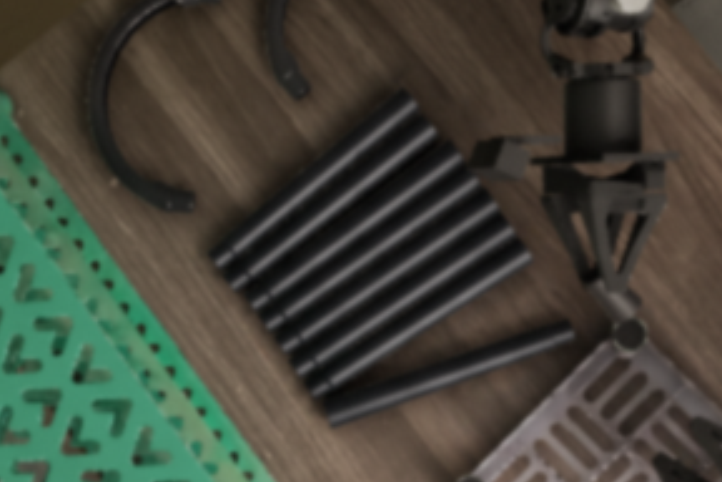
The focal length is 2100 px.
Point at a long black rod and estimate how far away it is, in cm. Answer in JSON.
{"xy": [319, 385], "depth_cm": 171.3}
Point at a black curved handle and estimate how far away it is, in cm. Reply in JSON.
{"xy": [171, 194], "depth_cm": 173.4}
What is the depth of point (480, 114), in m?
1.73
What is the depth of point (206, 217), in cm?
175.1
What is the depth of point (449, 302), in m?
1.70
